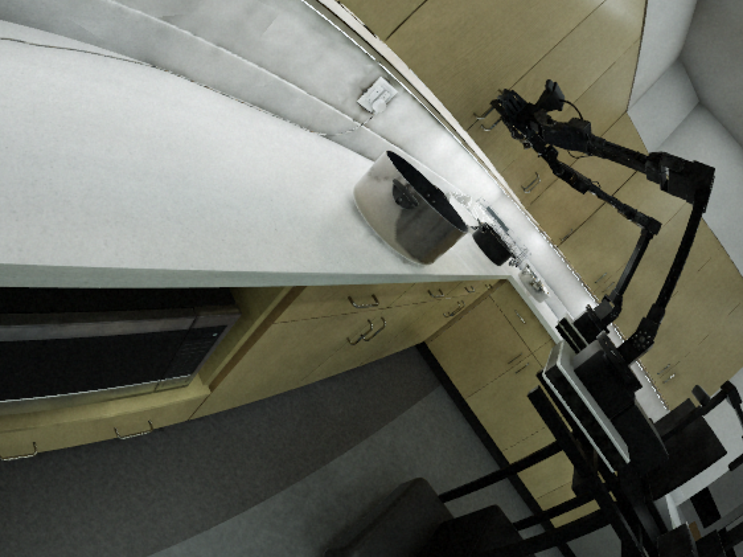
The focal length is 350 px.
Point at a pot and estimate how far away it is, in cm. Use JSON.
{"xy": [406, 196], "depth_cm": 69.9}
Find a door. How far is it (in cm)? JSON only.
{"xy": [685, 307], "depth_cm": 160.8}
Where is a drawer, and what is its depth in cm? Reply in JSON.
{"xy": [122, 425], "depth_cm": 61.9}
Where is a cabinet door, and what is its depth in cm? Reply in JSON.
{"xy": [571, 58], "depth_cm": 86.4}
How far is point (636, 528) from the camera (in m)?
0.40
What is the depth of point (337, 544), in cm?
88.3
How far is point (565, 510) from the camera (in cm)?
93.5
